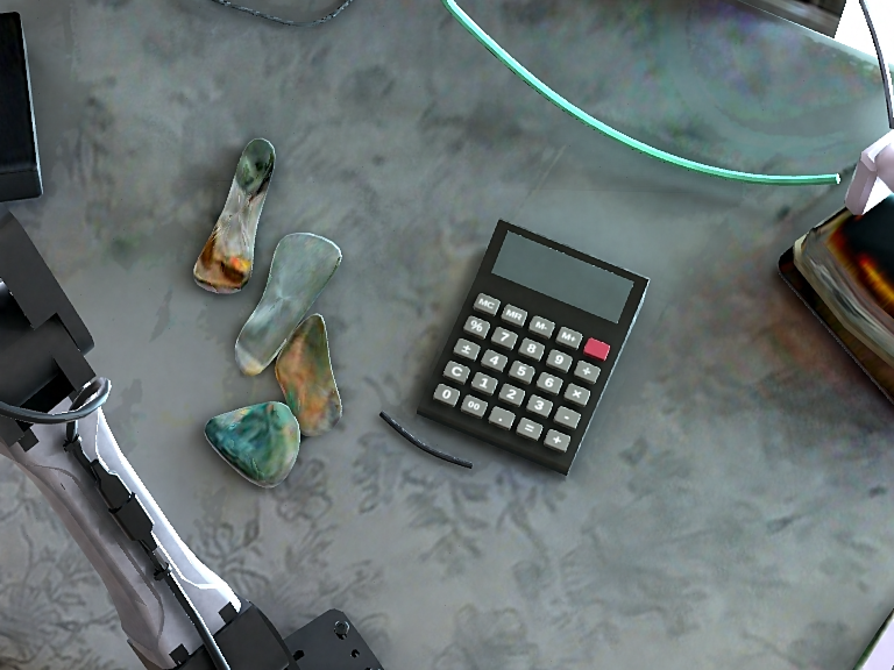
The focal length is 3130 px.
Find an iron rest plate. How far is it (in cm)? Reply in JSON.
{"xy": [865, 355], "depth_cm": 216.6}
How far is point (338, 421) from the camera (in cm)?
214.2
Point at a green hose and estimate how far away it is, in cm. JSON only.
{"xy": [637, 144], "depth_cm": 219.7}
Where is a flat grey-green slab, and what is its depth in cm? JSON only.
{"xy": [307, 259], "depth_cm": 218.4}
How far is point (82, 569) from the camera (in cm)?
209.8
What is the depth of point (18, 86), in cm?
217.5
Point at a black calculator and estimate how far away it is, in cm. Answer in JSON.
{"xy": [503, 392], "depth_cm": 213.7}
